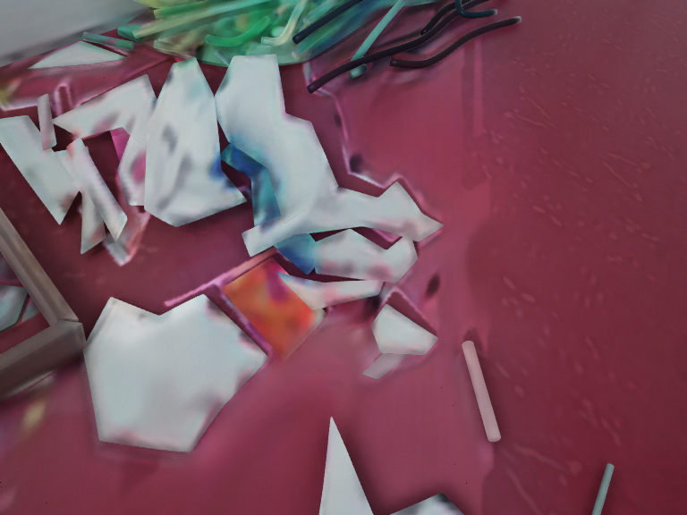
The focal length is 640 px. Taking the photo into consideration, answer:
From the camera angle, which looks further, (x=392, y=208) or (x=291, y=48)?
(x=291, y=48)

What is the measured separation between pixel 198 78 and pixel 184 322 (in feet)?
0.665

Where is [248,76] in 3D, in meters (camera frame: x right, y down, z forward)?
(-0.073, -0.139, 0.486)

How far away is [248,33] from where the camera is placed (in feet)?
1.678

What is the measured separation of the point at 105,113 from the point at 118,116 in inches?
0.42

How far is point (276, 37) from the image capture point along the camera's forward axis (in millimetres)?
515

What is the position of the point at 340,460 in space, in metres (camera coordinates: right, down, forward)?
(-0.002, 0.097, 0.305)

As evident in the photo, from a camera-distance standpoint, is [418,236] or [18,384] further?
[418,236]

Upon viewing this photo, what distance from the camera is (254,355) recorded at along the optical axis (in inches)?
14.06

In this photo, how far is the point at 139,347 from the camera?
34.6 centimetres

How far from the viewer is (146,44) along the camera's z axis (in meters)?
0.528

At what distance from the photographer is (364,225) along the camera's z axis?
43.1 centimetres

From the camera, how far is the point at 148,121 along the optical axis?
440 millimetres

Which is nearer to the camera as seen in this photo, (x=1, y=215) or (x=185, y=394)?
(x=185, y=394)

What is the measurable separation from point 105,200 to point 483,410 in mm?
260

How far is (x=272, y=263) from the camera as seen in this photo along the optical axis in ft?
1.306

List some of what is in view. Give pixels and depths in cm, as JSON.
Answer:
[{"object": "brown tray", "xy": [64, 340], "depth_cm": 32.5}]

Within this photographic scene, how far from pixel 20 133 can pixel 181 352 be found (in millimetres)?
202
